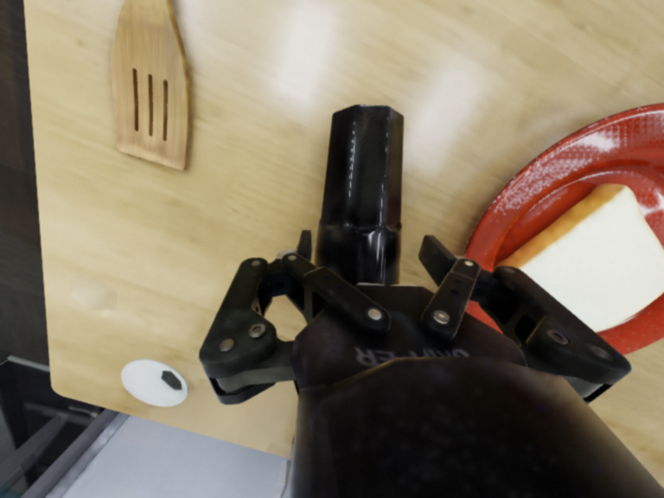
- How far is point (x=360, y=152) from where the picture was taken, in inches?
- 5.2 in
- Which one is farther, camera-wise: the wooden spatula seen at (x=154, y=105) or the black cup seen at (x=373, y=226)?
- The wooden spatula
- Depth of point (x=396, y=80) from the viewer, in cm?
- 16.5 cm
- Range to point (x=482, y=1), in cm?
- 14.8 cm
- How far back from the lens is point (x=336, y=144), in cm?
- 14.2 cm
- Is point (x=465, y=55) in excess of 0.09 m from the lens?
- Yes
